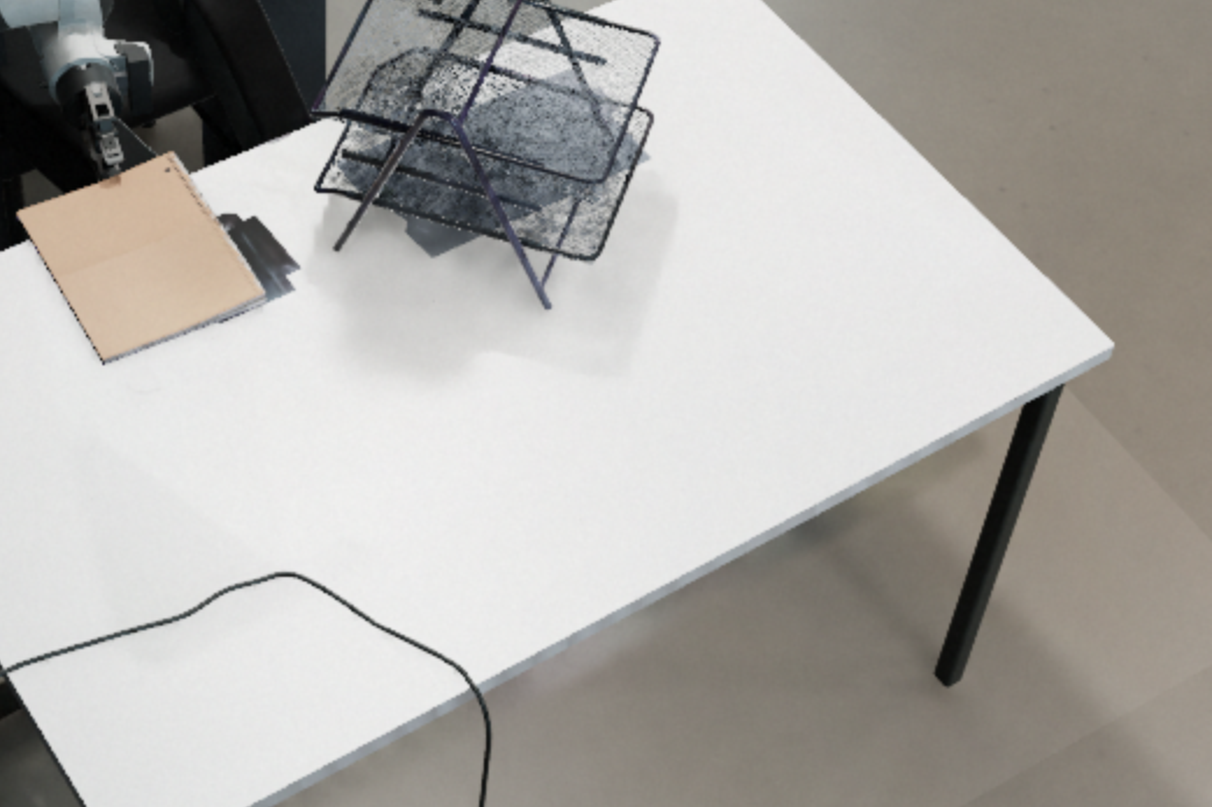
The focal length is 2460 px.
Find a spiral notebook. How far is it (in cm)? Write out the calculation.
Pixel: (108, 266)
Endpoints: (58, 289), (222, 226)
Apparent size = √((222 − 58)² + (289 − 226)²) = 176 px
Real size ≈ 20.4 cm
Distance = focal length × real size / apparent size = 2460 × 20.4 / 176 = 285.1 cm
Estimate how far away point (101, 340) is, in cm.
276.9
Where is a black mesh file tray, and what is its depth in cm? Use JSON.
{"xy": [389, 163], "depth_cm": 275.5}
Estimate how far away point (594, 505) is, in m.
2.67
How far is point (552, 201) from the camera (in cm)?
296.7
